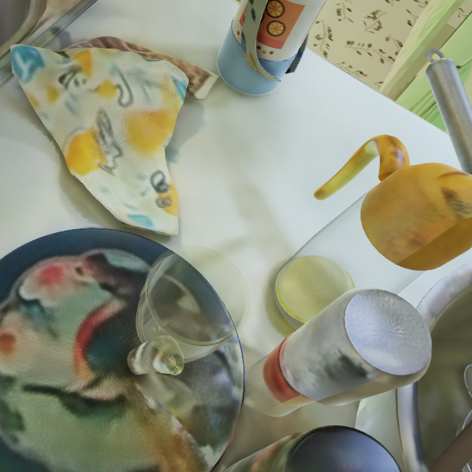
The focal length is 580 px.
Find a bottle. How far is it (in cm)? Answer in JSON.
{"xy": [376, 327], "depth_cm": 32.1}
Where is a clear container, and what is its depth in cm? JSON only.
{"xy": [175, 329], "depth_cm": 43.5}
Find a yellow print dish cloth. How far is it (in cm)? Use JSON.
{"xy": [110, 135], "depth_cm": 50.6}
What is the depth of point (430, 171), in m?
0.34
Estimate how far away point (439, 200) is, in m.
0.32
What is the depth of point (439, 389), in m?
0.47
